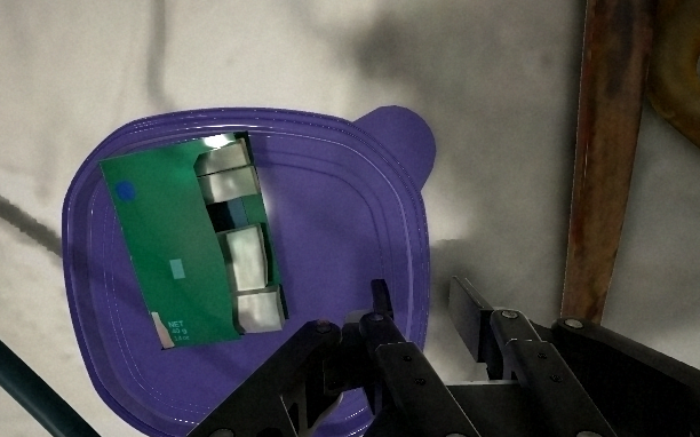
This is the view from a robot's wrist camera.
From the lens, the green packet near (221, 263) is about 144 mm away.
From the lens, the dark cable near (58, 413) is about 119 mm away.
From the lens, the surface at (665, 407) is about 97 mm away.
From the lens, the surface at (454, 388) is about 88 mm away.
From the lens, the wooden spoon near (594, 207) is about 148 mm away.
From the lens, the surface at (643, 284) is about 167 mm away.
